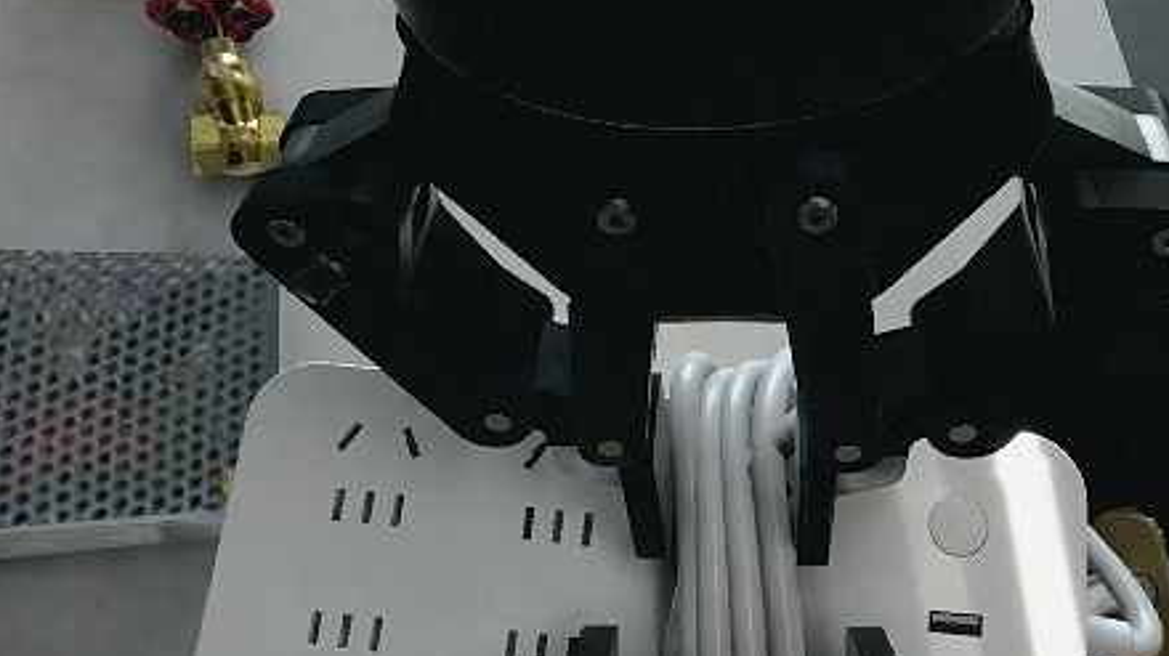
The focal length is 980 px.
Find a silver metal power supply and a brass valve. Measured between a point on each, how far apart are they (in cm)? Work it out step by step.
Silver metal power supply: pixel (91, 426), depth ≈ 31.2 cm
Brass valve: pixel (251, 136), depth ≈ 38.6 cm
Offset in the image plane ≈ 10.8 cm
Depth offset = 38.6 − 31.2 = 7.4 cm
Straight-line distance = √(offset in the image plane² + depth offset²) = √(10.8² + 7.4²) = 13.1 cm
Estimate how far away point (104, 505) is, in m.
0.306
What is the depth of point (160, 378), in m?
0.324
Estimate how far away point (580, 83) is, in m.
0.087
